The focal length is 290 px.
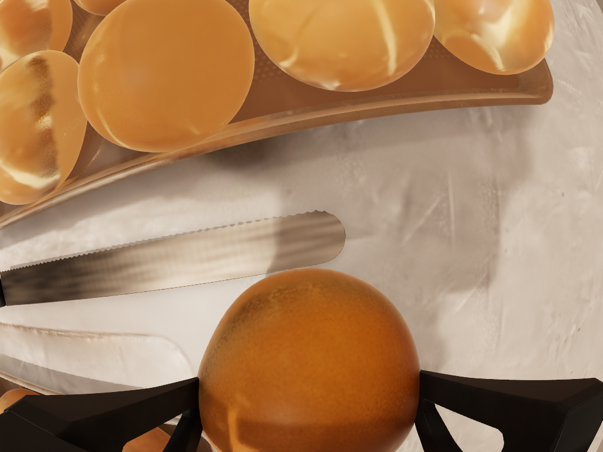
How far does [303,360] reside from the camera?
78mm

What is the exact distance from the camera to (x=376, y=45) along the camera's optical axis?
0.11 metres

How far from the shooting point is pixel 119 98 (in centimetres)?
9.9

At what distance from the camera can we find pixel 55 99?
0.377 ft

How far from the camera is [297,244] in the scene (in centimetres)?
16.2

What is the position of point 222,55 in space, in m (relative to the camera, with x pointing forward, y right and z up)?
(0.108, -0.034, 0.073)

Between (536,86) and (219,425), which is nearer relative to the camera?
(219,425)

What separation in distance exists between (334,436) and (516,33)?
20.7cm

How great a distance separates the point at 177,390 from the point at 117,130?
0.368 ft

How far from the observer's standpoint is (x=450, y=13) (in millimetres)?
122

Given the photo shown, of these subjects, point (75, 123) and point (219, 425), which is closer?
point (219, 425)

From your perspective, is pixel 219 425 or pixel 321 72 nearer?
pixel 219 425

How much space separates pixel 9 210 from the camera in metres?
0.16

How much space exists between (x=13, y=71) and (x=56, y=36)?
6.9 centimetres

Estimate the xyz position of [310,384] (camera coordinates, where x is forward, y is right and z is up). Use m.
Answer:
(0.075, 0.002, -0.045)

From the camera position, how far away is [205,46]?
10.1cm

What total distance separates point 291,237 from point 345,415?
0.338 ft
